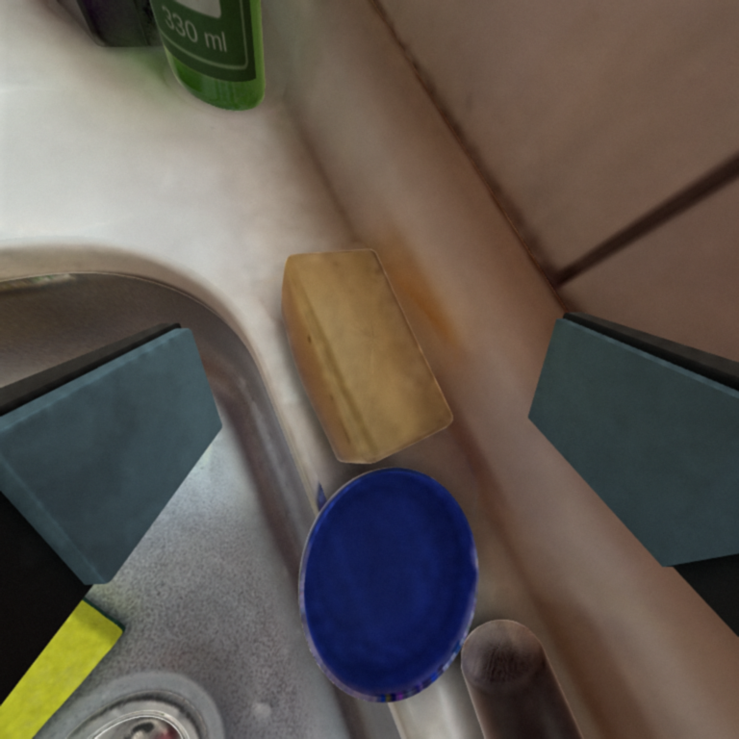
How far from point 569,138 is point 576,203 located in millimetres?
23

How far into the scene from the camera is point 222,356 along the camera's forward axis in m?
0.211

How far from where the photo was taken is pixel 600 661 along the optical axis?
0.128 m

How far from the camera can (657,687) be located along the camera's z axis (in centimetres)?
11.4

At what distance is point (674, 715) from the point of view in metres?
0.112

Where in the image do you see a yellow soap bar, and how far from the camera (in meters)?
(356, 314), 0.117 meters

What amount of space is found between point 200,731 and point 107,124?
1.311ft

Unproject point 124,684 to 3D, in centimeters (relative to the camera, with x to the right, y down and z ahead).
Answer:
(-17.0, 21.8, 18.9)

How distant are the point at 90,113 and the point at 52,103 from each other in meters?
0.016

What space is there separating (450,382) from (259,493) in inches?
7.49

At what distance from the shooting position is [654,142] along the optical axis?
83mm

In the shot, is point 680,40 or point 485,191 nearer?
point 680,40

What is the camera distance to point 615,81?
86 millimetres

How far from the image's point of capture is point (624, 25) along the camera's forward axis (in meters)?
0.081

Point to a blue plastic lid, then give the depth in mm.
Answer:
(391,621), 122 mm

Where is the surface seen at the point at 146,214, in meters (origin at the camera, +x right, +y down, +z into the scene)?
(-0.120, -0.084, 0.147)

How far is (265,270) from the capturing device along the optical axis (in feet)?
0.522

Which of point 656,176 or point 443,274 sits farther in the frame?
point 443,274

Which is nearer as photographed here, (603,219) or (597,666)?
(603,219)
